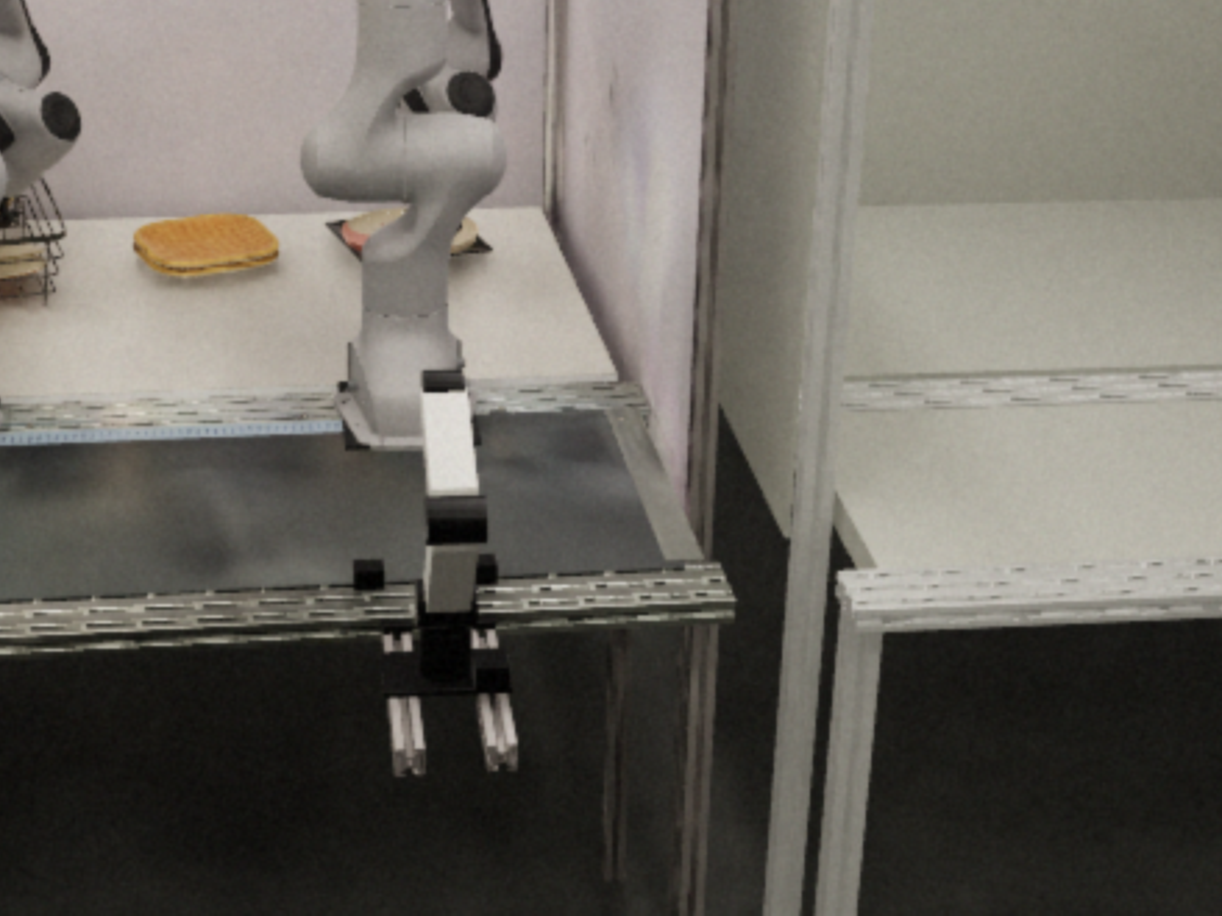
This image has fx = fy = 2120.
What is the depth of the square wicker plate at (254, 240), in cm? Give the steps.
True span ≈ 20.5 cm
Edge pixels: (142, 249), (272, 231)
Span in the image = √((272 - 142)² + (249 - 231)²) = 131 px
Depth = focal length × true span / span in the image = 2120 × 20.5 / 131 = 331.8 cm
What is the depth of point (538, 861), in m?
3.131
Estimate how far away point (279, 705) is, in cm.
351.1
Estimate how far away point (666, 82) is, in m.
2.597
